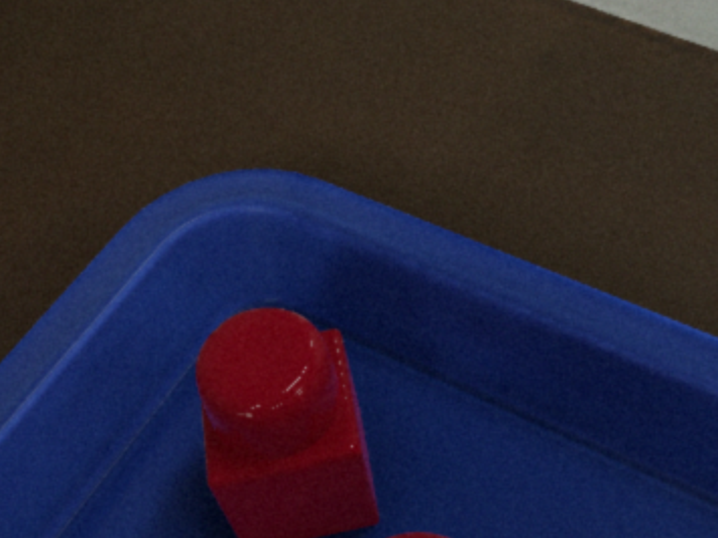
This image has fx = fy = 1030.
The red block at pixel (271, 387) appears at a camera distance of 19.8 centimeters.
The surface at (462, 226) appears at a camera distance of 29.3 centimeters.
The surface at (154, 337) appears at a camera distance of 26.3 centimeters.
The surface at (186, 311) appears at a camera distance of 26.9 centimeters.
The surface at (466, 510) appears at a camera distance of 24.0 centimeters.
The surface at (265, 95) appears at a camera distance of 33.4 centimeters.
